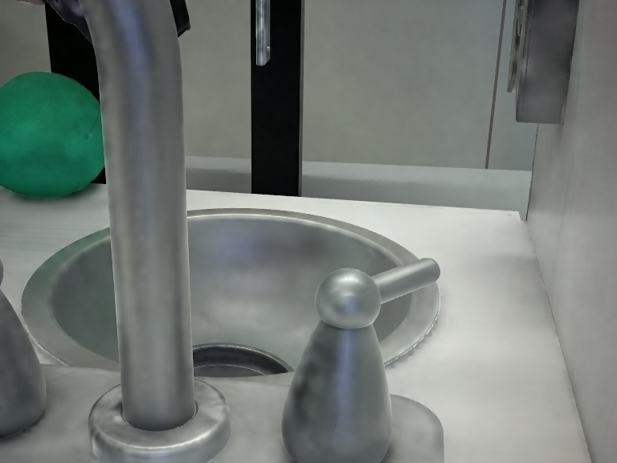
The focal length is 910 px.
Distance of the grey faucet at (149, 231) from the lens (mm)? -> 221 mm
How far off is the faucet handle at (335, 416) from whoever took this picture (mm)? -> 231 mm
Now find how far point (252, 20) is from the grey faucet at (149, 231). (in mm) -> 1274 mm
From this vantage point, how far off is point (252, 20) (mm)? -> 1450 mm
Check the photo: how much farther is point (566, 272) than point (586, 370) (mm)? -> 45 mm
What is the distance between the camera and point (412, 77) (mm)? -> 1865 mm
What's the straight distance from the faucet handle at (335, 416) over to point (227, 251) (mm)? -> 217 mm
